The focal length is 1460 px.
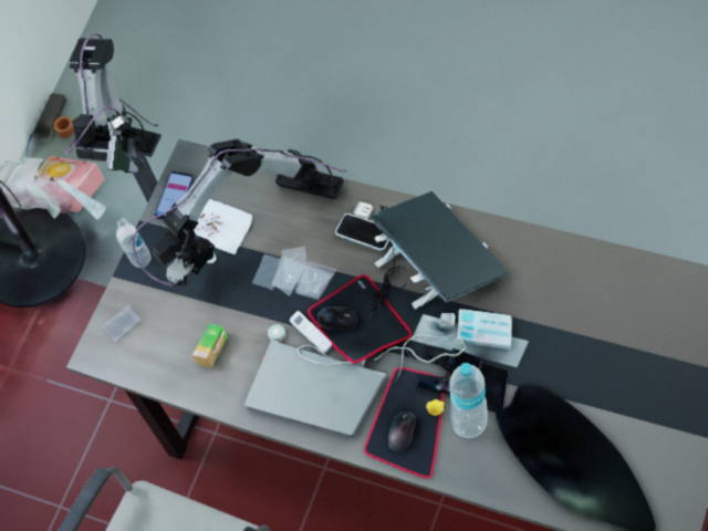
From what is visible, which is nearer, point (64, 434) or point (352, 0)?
point (64, 434)

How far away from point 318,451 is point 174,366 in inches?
19.71

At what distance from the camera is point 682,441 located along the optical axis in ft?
12.48

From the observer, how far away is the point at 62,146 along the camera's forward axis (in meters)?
5.52

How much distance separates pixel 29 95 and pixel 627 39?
2.24m

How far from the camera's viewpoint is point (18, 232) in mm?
5104

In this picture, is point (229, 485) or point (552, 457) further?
point (229, 485)

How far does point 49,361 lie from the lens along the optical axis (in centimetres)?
507.7

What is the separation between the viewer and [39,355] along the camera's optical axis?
16.710ft

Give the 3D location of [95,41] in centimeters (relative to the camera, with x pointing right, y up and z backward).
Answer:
(-74.4, 64.5, -421.2)

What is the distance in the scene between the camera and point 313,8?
5672mm

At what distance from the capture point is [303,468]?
4.75m

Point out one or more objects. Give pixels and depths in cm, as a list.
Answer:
- dark laptop (448,248): 410.5 cm
- black red edged mouse mat (385,329): 408.3 cm
- zip bag (127,315): 421.6 cm
- clear water bottle (472,398): 368.4 cm
- silver laptop (302,392): 400.1 cm

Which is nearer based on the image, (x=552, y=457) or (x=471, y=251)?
(x=552, y=457)

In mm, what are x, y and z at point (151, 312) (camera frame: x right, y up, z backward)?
(-586, -136, -4223)

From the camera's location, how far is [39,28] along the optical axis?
214.94 inches

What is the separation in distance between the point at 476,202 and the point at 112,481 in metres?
1.57

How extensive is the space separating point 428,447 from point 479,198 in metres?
1.47
